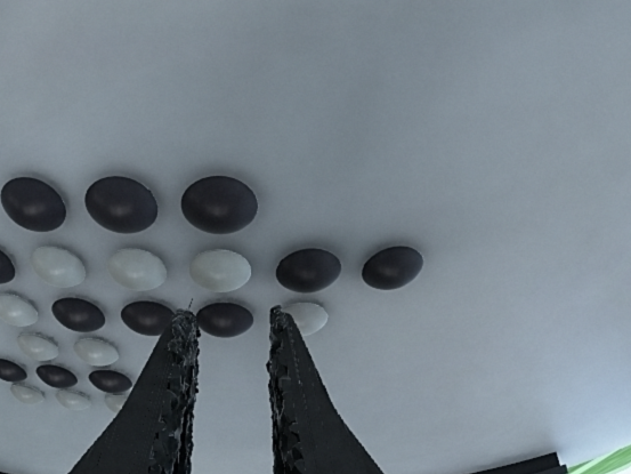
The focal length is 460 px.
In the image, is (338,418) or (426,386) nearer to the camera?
(338,418)

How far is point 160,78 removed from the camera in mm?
83

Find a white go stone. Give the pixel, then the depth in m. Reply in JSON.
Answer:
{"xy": [209, 276], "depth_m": 0.119}

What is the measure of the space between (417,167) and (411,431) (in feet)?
0.63

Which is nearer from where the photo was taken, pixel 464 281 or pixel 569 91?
pixel 569 91

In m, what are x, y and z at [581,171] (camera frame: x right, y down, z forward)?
(0.077, -0.017, 0.117)

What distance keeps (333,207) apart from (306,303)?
1.49 inches

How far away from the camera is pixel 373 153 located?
0.339 ft

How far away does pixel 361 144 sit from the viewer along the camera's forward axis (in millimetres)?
101

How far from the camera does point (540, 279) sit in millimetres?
151

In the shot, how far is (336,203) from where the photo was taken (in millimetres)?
113

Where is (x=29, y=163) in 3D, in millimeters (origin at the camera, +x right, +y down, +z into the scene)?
(-67, -16, 92)

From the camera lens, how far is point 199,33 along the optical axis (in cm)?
7.8

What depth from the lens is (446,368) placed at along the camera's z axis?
0.624ft

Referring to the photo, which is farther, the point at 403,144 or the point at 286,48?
the point at 403,144

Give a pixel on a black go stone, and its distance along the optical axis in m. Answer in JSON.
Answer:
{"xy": [140, 312], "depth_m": 0.130}

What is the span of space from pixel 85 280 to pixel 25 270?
19mm

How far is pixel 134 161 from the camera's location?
0.10 metres

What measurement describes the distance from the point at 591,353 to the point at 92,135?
0.818 ft
